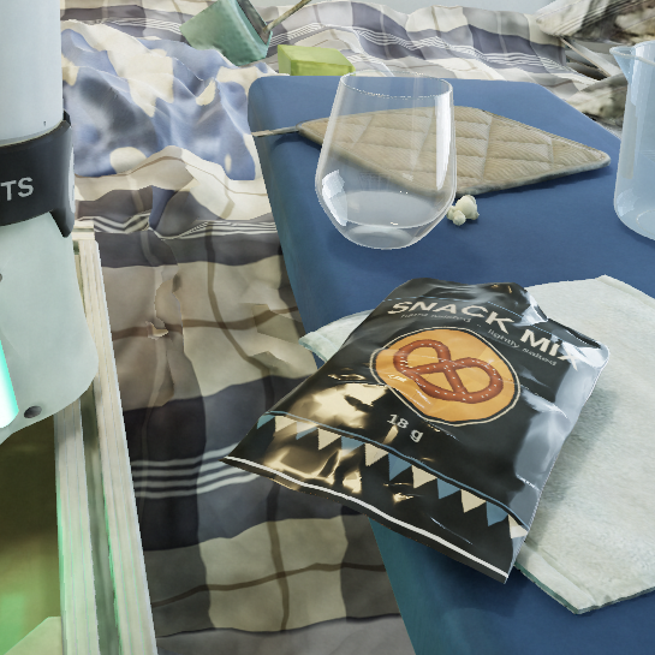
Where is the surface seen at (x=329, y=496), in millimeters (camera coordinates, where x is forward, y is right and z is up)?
(353, 1, -66)

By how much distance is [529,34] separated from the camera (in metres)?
2.148

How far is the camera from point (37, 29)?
1.339 ft

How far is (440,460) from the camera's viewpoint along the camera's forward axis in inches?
14.45

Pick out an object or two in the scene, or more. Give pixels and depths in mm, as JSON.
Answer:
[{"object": "clear glass container", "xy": [396, 182], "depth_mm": 579}, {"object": "black packet", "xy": [432, 394], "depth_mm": 395}]

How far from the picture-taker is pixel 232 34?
5.682ft

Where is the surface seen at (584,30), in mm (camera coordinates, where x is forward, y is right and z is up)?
(2094, 561, 645)

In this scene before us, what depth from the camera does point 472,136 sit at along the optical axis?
0.843 m

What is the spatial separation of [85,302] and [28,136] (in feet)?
0.700

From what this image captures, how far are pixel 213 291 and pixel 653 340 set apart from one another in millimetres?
545

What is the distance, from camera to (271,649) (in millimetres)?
1051

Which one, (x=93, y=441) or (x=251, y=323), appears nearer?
(x=93, y=441)

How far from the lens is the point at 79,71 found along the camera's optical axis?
131.7cm

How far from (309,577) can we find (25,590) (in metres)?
0.597

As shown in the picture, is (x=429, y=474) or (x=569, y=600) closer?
(x=569, y=600)

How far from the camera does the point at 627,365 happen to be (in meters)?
0.494

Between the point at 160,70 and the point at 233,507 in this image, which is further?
the point at 160,70

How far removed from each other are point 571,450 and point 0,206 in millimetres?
282
